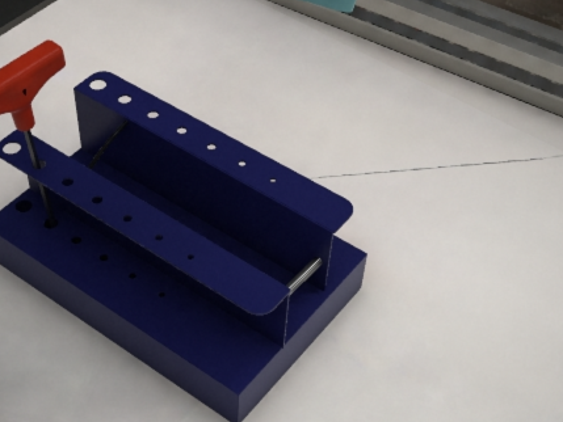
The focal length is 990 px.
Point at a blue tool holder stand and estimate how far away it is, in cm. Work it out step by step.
Pixel: (187, 235)
Edge pixels: (98, 332), (232, 137)
Size in the image = sqrt((232 - 98)^2 + (332 - 137)^2) = 237 px
Actual size ≈ 13.3 cm
Depth = focal length * actual size / size in the image = 990 * 13.3 / 237 = 55.6 cm
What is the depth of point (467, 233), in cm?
61.9
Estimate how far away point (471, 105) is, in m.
0.70
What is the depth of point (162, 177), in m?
0.58
